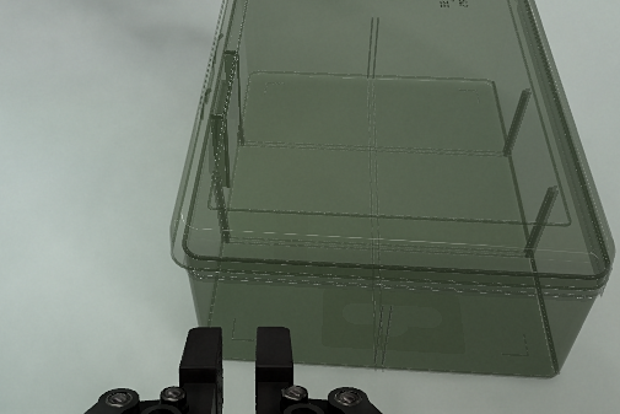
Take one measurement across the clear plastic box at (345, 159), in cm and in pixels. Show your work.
Real size ~ 11.4 cm
Opposite edges: (186, 152), (591, 172)
Size in the image = sqrt((591 - 186)**2 + (172 - 152)**2) = 405 px
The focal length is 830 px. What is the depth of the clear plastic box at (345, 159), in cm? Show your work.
Distance = focal length * real size / size in the image = 830 * 11.4 / 405 = 23.4 cm
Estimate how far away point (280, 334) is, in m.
0.178
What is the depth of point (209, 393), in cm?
16.3
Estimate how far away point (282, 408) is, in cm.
15.6
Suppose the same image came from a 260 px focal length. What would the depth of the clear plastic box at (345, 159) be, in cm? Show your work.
Distance = focal length * real size / size in the image = 260 * 11.4 / 405 = 7.3 cm
